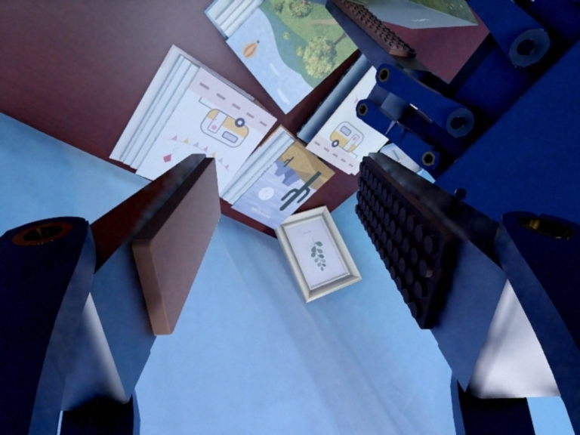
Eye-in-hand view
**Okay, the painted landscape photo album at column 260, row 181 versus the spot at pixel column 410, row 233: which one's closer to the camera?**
The spot at pixel column 410, row 233.

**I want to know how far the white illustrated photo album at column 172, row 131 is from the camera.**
~41.0 cm.

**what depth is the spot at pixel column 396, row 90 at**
~13.5 cm.

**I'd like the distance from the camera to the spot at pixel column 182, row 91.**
~38.4 cm.

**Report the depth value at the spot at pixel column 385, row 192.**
~7.3 cm.

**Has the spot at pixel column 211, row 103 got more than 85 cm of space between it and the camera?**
Nope.

